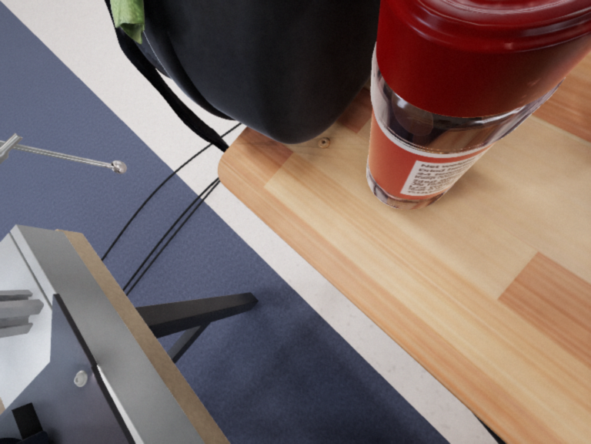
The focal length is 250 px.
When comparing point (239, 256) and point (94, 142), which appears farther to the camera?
point (94, 142)

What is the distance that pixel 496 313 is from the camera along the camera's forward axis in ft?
0.381

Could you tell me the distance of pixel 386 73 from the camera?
61 millimetres

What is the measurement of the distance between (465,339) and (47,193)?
135.6 cm

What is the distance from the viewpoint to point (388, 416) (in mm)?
559

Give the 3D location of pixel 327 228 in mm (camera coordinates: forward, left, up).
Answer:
(143, -18, -4)

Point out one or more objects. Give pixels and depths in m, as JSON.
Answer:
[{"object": "spice jar", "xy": [409, 177], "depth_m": 0.095}]

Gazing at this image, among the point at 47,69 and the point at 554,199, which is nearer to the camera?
the point at 554,199

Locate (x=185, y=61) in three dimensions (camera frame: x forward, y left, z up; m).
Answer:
(0.093, 0.041, 0.060)

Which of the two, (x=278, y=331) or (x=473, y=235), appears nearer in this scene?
(x=473, y=235)

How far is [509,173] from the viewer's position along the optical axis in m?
0.127

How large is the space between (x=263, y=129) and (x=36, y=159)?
1411 millimetres

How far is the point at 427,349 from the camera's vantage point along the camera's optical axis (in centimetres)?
12.0

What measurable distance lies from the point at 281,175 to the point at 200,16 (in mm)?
91

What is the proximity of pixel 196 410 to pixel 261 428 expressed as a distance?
59.5cm

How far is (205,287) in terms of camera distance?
0.730m

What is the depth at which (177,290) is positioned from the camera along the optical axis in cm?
74.9

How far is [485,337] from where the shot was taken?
11.5cm
